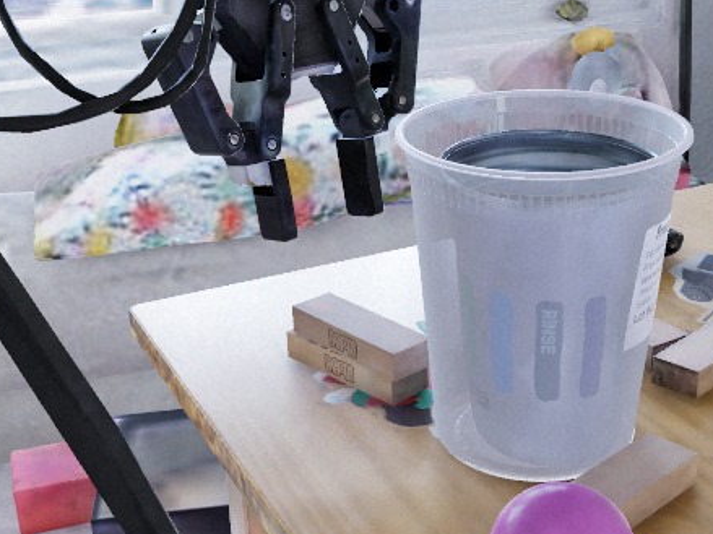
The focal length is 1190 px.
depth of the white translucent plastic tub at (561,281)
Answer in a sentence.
The depth of the white translucent plastic tub at (561,281) is 17.2 inches.
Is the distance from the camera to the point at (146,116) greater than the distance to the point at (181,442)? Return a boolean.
true
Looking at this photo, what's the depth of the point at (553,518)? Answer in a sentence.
In this image, the depth of the point at (553,518) is roughly 15.0 inches.
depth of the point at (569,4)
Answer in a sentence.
The distance from the camera to the point at (569,4) comes out to 87.0 inches.
